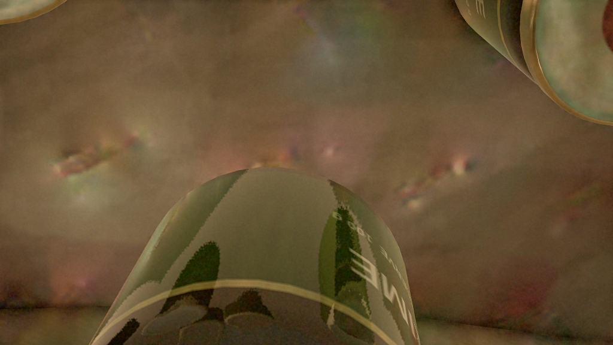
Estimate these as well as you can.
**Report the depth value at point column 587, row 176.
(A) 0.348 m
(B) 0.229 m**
(B)

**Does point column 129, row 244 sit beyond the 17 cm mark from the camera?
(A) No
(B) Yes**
(B)

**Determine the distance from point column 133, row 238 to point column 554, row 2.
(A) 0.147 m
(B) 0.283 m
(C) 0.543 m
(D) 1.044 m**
(A)

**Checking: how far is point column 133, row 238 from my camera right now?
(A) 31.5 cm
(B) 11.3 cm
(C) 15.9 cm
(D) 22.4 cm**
(D)

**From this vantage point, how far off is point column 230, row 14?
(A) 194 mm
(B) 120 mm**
(A)

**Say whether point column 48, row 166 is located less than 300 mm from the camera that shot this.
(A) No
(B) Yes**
(B)

